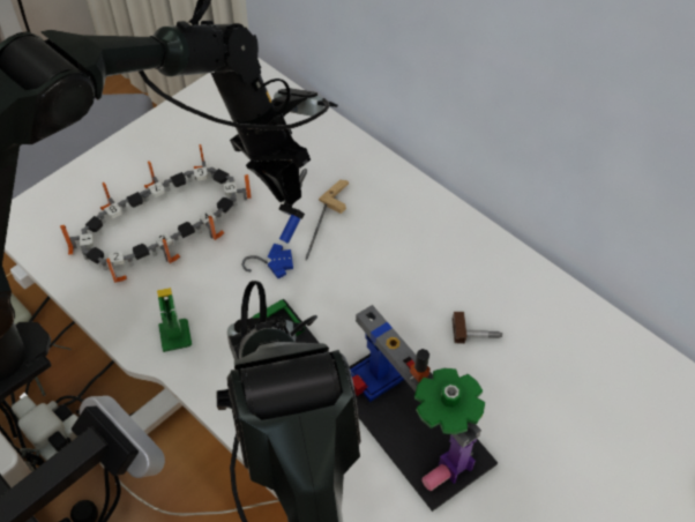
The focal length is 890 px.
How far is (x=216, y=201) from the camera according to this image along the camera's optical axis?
1489mm

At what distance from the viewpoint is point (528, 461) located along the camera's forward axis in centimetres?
122.3

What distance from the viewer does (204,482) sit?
1.970 metres

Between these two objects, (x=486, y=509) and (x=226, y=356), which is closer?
(x=486, y=509)

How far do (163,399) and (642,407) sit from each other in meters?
1.147

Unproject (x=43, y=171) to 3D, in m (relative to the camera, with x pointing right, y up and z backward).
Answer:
(-0.659, 0.194, -1.925)

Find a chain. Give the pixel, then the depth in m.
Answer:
(163, 238), 1.410 m

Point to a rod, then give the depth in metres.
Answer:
[339,186], 1.499 metres

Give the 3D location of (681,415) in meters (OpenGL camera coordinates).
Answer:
(0.475, -0.219, -1.265)

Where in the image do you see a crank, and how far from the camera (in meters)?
[289, 235], 1.194 meters

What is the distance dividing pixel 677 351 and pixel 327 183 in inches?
24.37

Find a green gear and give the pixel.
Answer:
(466,402)

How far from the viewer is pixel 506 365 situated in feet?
4.299

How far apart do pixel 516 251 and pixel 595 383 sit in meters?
0.255

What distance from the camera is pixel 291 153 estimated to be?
3.722 ft

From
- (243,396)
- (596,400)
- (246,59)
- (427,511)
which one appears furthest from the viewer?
(596,400)

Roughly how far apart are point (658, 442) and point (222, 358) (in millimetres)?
632

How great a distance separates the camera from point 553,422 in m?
1.258

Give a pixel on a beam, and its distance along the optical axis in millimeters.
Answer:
(390, 347), 1174 millimeters

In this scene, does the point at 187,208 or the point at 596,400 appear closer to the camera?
the point at 596,400

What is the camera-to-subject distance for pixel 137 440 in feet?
2.442

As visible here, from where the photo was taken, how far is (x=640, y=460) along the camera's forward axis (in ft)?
4.020

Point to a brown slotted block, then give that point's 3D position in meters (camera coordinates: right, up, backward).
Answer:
(460, 328), at (0.167, -0.100, -1.324)
